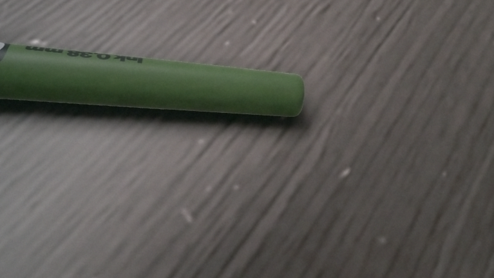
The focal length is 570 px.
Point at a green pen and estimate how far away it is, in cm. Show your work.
Location: (78, 86)
Edges: (102, 105), (107, 53)
Size in the image = √((107 - 102)² + (105 - 53)²) = 52 px
Actual size ≈ 1.1 cm
Distance = focal length · actual size / size in the image = 570 · 1.1 / 52 = 12.1 cm
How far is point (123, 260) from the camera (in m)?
0.11
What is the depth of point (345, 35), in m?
0.15
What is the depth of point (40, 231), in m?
0.11
